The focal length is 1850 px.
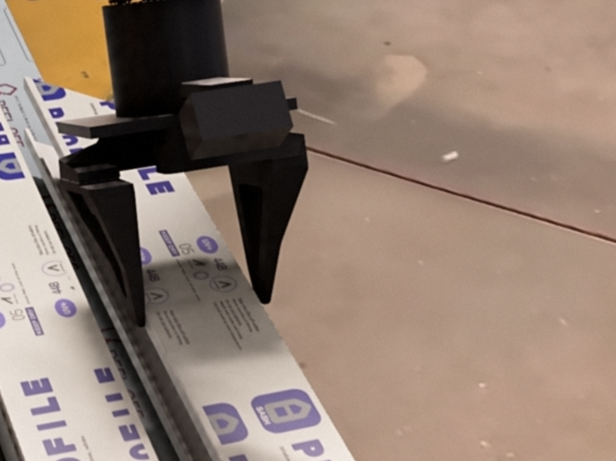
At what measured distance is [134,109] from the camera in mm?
873

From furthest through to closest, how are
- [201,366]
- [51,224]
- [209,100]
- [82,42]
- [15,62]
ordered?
1. [82,42]
2. [15,62]
3. [51,224]
4. [201,366]
5. [209,100]

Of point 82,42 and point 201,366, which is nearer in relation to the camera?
point 201,366

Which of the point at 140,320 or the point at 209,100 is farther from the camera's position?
the point at 140,320

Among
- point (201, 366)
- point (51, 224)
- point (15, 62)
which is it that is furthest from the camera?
point (15, 62)

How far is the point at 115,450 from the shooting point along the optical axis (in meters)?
0.825

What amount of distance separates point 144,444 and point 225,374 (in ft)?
0.174

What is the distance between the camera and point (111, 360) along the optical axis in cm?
87.6

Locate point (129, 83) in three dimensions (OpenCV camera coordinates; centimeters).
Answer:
(-8.4, -6.9, 87.1)

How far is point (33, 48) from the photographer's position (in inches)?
49.34

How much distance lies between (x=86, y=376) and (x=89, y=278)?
0.143 metres

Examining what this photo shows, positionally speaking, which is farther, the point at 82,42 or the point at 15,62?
the point at 82,42

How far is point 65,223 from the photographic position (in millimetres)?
1014

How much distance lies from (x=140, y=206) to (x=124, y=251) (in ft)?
0.310

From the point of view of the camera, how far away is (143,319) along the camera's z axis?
888 mm

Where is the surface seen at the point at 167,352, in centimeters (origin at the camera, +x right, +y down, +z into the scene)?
(-6.6, 5.7, 86.5)

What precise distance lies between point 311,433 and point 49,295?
165 mm

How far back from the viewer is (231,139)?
801 millimetres

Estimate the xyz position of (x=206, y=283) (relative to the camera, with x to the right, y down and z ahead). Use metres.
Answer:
(-0.050, 0.026, 0.911)

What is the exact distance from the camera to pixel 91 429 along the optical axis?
835mm

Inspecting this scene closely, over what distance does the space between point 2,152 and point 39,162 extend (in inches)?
1.57

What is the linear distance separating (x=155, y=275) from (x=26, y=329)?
0.226 feet

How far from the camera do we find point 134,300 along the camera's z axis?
88.2 centimetres
